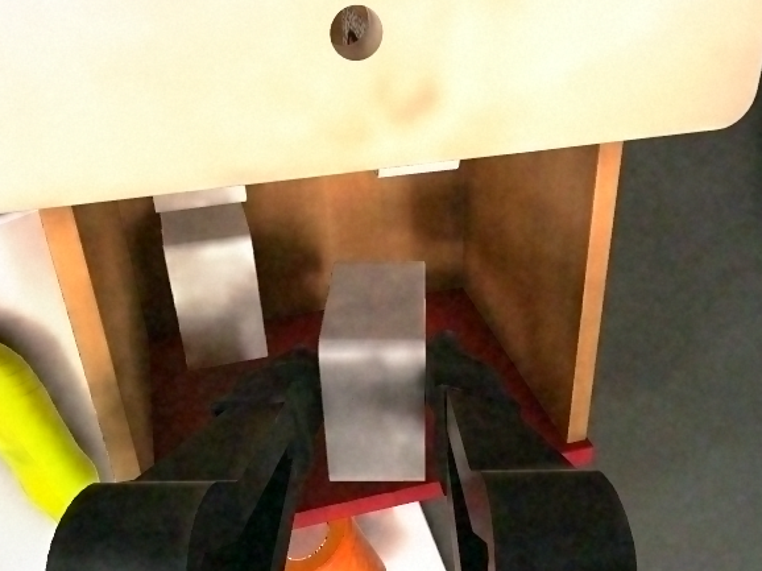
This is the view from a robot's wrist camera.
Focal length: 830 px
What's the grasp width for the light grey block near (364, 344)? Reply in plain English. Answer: Approximately 0.8 in.
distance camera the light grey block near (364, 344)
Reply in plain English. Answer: 6.4 in from the camera.
